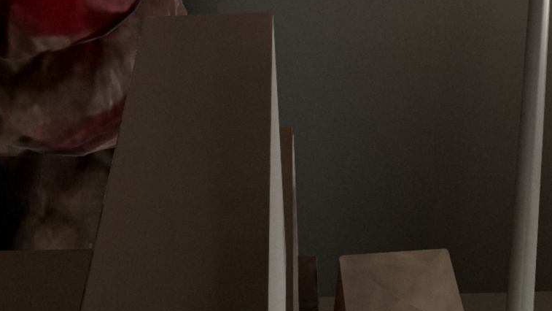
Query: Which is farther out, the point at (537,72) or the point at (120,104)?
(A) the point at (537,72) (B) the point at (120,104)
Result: B
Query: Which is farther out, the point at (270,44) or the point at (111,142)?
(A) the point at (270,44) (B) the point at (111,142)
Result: B
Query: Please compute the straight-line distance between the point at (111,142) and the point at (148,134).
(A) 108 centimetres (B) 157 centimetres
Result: B
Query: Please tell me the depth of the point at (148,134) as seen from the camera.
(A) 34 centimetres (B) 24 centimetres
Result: B
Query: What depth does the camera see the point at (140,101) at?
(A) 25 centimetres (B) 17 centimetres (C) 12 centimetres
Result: A
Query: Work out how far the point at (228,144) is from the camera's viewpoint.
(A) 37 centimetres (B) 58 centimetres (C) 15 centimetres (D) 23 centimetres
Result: D
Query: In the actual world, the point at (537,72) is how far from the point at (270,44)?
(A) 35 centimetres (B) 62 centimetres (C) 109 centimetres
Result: C
